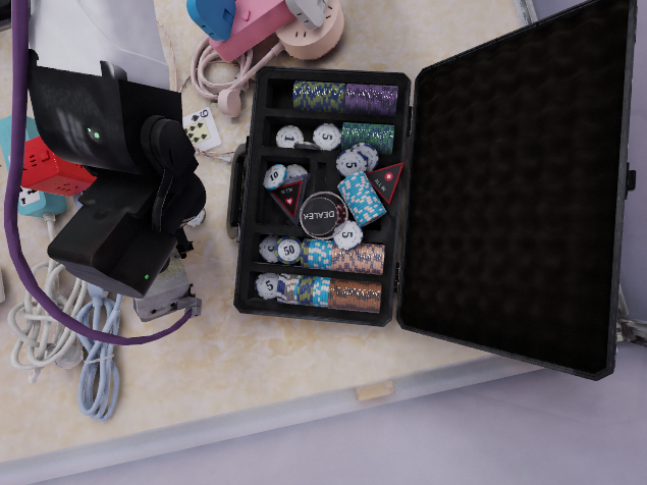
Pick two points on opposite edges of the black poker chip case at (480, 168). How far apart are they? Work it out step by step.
Actual span ~ 41.7 cm
Opposite edges: (245, 142), (635, 186)
Apparent span = sqrt((635 - 245)**2 + (186 - 142)**2) = 392 px
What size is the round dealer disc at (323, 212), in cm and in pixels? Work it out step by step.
Actual span ~ 6.3 cm
Opposite edges: (323, 191), (323, 239)
Apparent span = 239 - 191 = 48 px
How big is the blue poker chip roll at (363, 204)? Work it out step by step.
Actual span ~ 6.3 cm
Opposite edges: (349, 176), (373, 221)
Apparent span = sqrt((373 - 349)**2 + (221 - 176)**2) = 51 px
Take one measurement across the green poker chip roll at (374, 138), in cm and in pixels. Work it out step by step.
Actual span ~ 6.6 cm
Opposite edges: (341, 136), (393, 140)
Apparent span = sqrt((393 - 341)**2 + (140 - 136)**2) = 52 px
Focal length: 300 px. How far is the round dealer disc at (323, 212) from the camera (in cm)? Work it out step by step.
Depth = focal length * actual span / apparent span = 300 * 6.3 / 48 = 39.4 cm
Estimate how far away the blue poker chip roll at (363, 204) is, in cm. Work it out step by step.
Depth = focal length * actual span / apparent span = 300 * 6.3 / 51 = 37.1 cm
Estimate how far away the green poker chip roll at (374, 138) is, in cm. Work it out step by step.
Depth = focal length * actual span / apparent span = 300 * 6.6 / 52 = 38.1 cm
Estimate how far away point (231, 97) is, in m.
0.436
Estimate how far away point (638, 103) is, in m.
0.363
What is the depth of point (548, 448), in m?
0.270
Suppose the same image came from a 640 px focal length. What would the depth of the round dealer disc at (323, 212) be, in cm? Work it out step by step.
Depth = focal length * actual span / apparent span = 640 * 6.3 / 48 = 84.0 cm
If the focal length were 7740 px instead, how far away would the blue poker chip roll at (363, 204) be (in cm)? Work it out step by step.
Depth = focal length * actual span / apparent span = 7740 * 6.3 / 51 = 956.1 cm
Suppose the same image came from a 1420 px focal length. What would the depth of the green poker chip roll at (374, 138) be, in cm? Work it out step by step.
Depth = focal length * actual span / apparent span = 1420 * 6.6 / 52 = 180.2 cm
